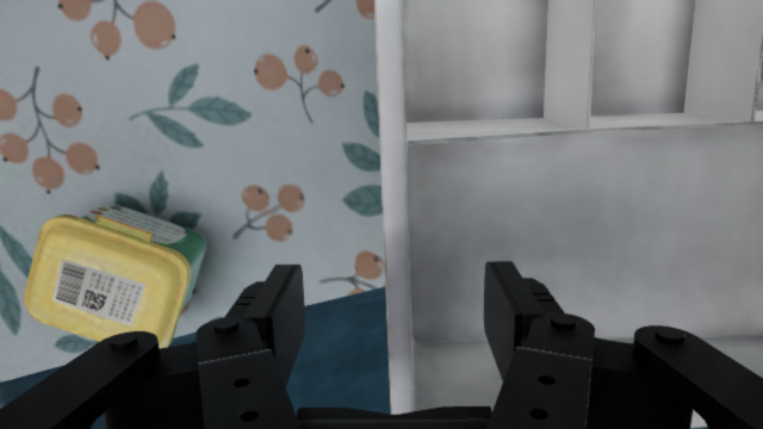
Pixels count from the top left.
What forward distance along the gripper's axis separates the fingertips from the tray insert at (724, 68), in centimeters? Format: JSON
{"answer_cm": 2.4}
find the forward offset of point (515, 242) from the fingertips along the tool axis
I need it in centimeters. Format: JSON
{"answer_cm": 4.4}
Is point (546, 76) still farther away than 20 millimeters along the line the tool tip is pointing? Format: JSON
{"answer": true}
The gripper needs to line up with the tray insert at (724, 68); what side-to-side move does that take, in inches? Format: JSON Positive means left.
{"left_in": -3.7}
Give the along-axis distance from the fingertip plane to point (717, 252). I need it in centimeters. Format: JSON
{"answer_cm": 4.4}
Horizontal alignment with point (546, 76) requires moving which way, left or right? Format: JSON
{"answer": "right"}
